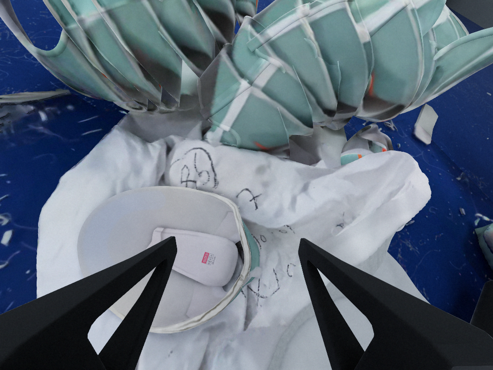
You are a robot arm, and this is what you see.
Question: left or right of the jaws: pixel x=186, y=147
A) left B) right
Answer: A) left

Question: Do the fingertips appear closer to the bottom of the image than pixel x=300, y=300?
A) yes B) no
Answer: B) no

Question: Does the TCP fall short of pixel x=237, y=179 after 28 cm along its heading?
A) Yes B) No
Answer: B) No

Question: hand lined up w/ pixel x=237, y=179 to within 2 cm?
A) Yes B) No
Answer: A) Yes

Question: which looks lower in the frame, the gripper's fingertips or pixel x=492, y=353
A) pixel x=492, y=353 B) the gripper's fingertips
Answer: A) pixel x=492, y=353

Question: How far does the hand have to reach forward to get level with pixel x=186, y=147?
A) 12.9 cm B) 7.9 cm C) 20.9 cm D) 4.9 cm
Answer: C) 20.9 cm

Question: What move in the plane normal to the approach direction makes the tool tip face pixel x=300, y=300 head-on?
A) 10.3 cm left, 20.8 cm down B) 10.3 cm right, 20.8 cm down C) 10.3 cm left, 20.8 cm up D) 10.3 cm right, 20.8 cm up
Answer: B) 10.3 cm right, 20.8 cm down

